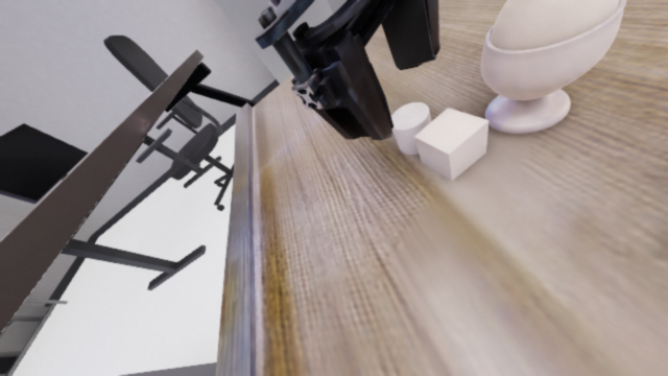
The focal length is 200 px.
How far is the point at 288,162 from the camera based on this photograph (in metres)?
0.256

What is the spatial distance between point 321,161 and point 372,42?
0.784 ft

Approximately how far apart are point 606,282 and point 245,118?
47.2 centimetres

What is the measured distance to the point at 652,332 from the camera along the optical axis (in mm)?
71

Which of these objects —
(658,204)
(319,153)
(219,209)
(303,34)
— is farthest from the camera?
(219,209)

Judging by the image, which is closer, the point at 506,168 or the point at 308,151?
the point at 506,168

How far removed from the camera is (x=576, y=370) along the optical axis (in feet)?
0.247

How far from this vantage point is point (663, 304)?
0.073 meters

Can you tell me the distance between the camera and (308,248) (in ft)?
0.554

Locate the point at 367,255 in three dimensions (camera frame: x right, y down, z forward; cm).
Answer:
(2.4, 4.8, 13.9)

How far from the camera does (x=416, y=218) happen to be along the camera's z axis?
135mm

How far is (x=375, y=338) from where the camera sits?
112 mm

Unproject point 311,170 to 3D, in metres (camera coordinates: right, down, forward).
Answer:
(-0.026, -0.020, 0.222)

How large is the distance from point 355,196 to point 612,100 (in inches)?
6.51

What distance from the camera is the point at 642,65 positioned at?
11.5 centimetres

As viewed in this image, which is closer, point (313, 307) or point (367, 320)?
point (367, 320)

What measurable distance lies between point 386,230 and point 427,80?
0.165 m
